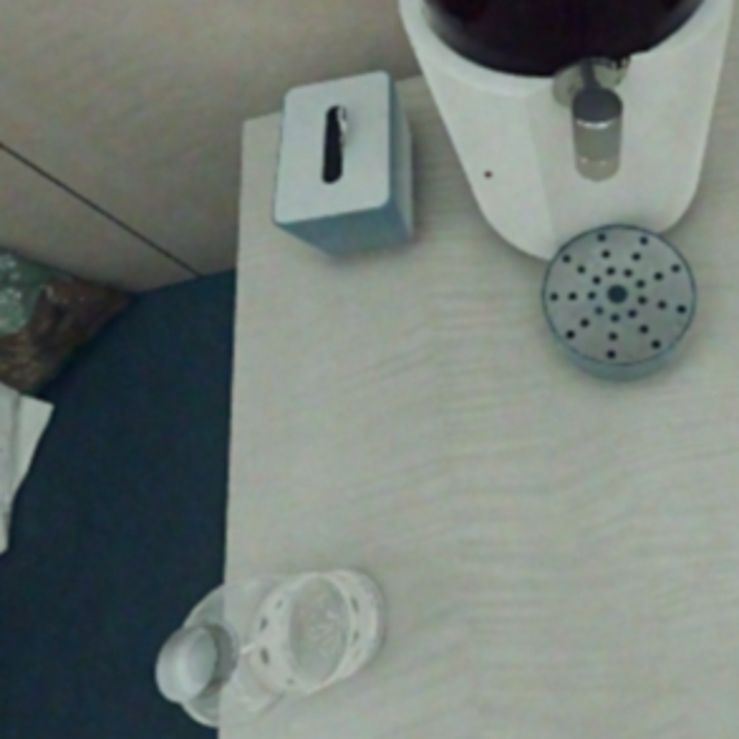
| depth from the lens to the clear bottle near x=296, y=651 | 36.8 cm. |
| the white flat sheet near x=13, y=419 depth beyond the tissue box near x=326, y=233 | 56.2 cm. |
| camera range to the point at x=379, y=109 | 51.4 cm. |
